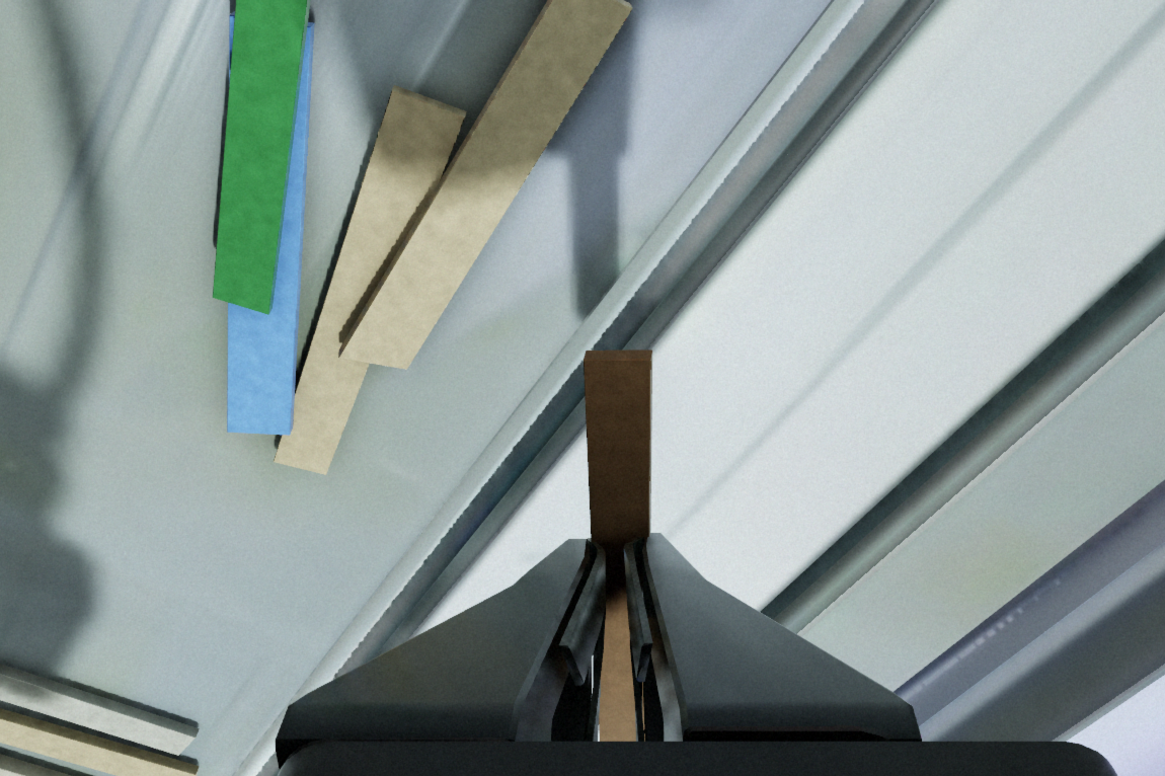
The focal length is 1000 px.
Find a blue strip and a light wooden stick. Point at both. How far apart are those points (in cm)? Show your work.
Blue strip: at (265, 340), depth ≈ 19.8 cm
Light wooden stick: at (420, 259), depth ≈ 18.9 cm
Offset in the image plane ≈ 3.6 cm
Depth offset = 19.8 - 18.9 = 0.9 cm
Straight-line distance = √(offset in the image plane² + depth offset²) = √(3.6² + 0.9²) = 3.7 cm
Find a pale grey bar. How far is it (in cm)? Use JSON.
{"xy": [124, 716], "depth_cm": 26.8}
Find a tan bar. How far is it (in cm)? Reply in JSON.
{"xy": [147, 772], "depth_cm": 28.3}
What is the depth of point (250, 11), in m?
0.161
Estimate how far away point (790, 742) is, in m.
0.082
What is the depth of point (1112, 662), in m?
0.260
